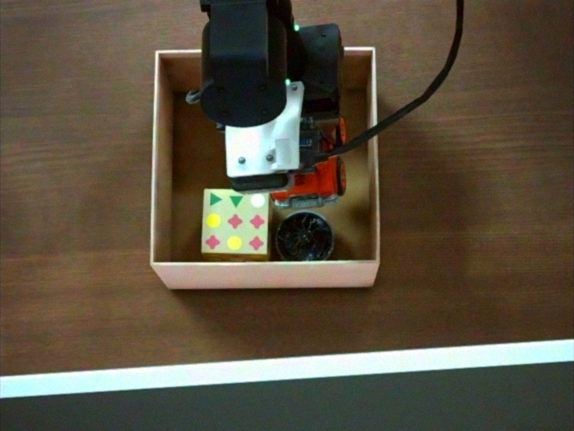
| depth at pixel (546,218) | 1093 millimeters |
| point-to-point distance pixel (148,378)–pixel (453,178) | 485 millimeters |
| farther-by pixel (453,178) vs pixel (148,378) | 410 millimeters |
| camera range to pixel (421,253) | 1089 millimeters |
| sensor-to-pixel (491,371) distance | 678 millimeters |
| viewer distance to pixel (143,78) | 1134 millimeters |
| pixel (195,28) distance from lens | 1143 millimeters |
